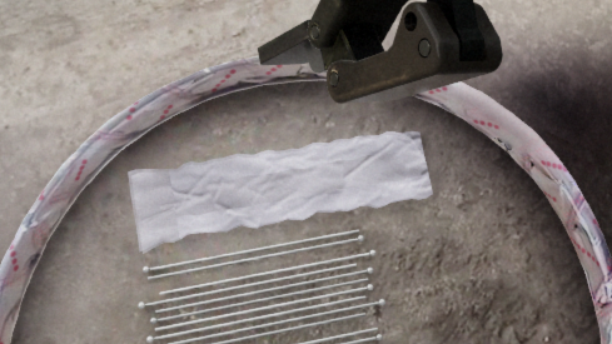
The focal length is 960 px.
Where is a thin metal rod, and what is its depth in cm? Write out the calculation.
Location: (323, 245)
Edge pixels: (147, 277), (363, 237)
Apparent size = sqrt((363 - 147)^2 + (277 - 237)^2) = 220 px
Actual size: about 16.1 cm
Depth = focal length * actual size / apparent size = 960 * 16.1 / 220 = 70.3 cm
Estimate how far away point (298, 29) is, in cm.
34.1
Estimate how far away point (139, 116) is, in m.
0.686
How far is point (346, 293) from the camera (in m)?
0.720
